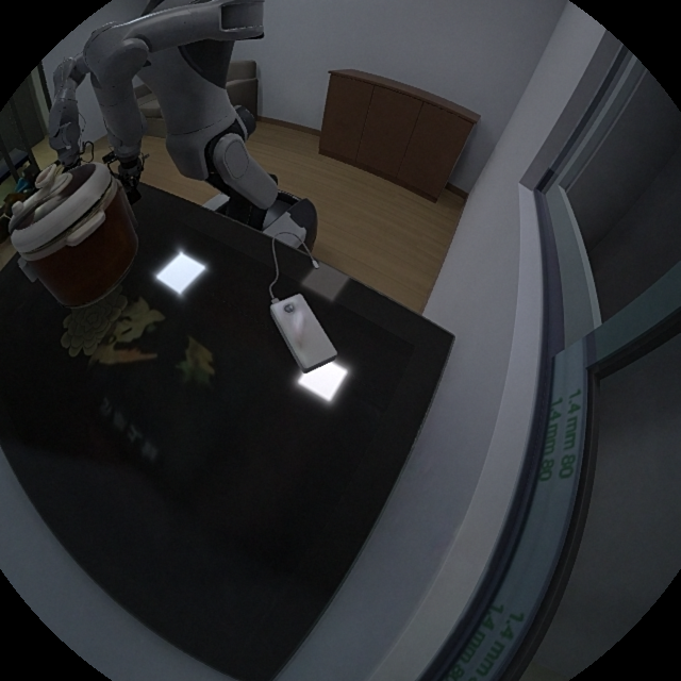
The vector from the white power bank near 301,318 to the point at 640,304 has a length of 528 millimetres.
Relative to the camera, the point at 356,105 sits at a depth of 1721 millimetres.
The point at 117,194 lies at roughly 413 millimetres from the camera.
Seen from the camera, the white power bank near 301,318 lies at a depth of 532 millimetres.
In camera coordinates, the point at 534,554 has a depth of 164 millimetres.
